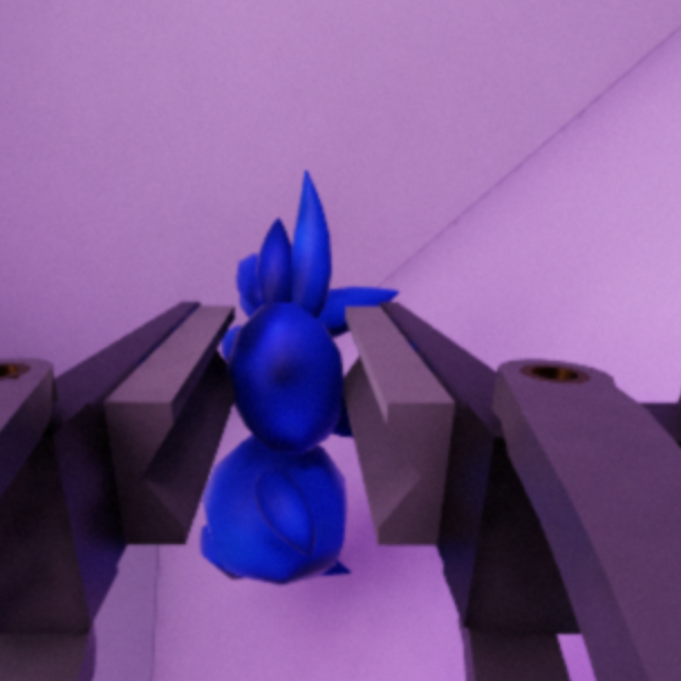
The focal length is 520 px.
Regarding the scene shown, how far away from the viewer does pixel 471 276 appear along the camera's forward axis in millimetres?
239

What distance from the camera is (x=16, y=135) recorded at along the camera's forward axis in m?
0.215

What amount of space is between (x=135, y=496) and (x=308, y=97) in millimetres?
206

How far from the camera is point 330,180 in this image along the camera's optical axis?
0.820ft

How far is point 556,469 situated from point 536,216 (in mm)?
223

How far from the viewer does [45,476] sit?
44 millimetres

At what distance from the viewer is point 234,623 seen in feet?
0.642

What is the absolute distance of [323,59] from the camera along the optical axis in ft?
0.742

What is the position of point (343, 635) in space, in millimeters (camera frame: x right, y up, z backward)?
(1, -102, -161)

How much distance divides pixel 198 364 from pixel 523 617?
0.168ft

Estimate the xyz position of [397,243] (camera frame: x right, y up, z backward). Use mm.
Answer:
(26, 42, -273)

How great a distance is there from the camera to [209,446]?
0.081m

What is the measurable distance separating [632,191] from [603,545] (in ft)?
0.708

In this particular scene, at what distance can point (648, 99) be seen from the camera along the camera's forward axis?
23.7 cm

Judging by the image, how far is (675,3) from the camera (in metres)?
0.247

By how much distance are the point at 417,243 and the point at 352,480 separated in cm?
12.8

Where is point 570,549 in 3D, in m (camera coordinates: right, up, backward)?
(0.012, -0.011, -0.026)
